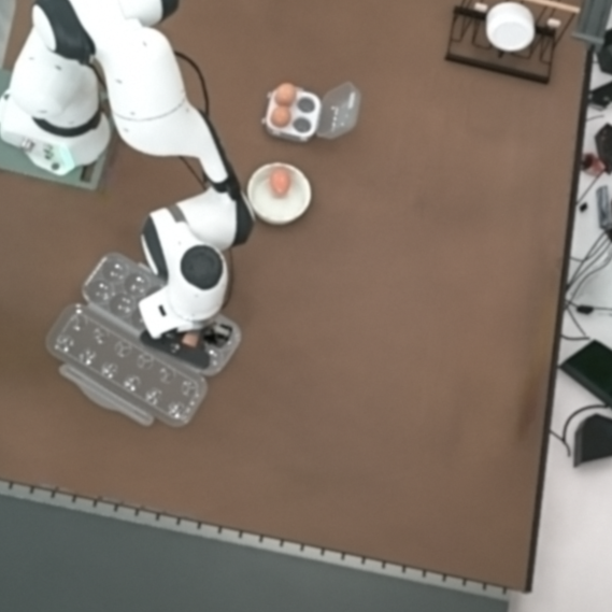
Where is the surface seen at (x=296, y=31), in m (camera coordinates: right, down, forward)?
(-0.020, -0.566, 2.629)

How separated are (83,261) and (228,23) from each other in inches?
23.48

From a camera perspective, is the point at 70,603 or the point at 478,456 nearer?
the point at 70,603

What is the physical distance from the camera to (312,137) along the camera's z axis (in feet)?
8.38

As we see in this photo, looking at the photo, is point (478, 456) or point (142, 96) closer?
point (142, 96)

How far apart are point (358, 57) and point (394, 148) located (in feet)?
0.71

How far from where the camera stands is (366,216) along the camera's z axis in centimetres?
251.2

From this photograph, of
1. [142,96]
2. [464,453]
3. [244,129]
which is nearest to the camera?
[142,96]

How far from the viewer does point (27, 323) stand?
7.727 ft

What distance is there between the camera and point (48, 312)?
236.7 centimetres

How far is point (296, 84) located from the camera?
258.8cm

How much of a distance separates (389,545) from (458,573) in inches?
5.18

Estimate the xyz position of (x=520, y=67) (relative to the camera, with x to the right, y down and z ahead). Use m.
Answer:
(0.451, -0.502, 2.672)

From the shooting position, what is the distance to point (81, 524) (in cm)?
225.4

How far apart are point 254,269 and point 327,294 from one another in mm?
147

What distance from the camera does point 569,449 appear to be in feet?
8.26

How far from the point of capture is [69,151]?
239.8cm

